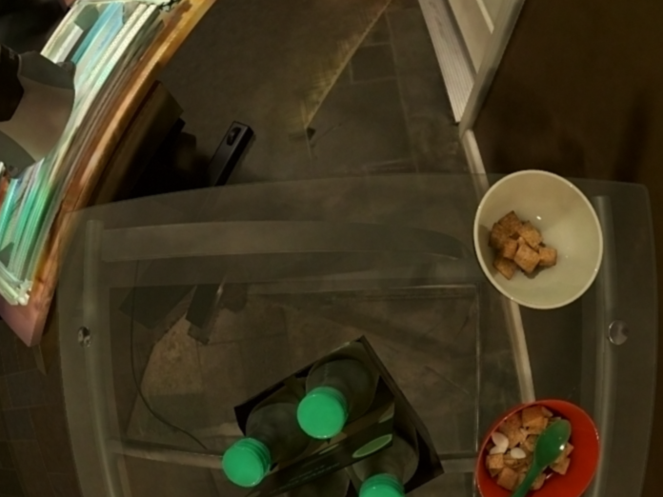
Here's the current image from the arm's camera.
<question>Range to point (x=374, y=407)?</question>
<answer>about 287 mm</answer>
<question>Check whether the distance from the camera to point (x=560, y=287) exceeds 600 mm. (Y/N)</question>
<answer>N</answer>
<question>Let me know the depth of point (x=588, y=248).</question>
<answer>about 280 mm</answer>
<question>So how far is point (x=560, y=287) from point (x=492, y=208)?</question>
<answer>about 92 mm</answer>
